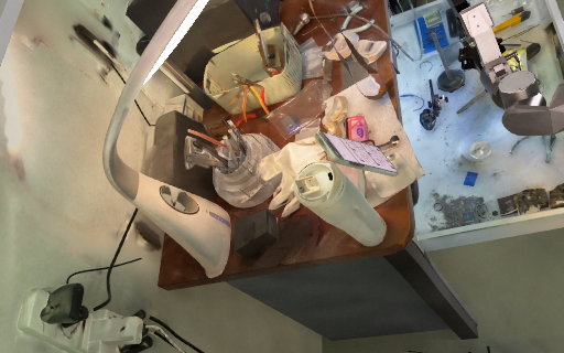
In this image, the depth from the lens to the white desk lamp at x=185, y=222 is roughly 1.055 metres.
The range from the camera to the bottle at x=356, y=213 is 0.901 metres.
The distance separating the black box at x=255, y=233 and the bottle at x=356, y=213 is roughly 0.264 metres.
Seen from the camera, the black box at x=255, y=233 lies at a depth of 1.090 metres.
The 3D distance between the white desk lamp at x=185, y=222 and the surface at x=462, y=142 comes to 0.708 metres.
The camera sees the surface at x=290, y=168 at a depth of 1.136 metres.
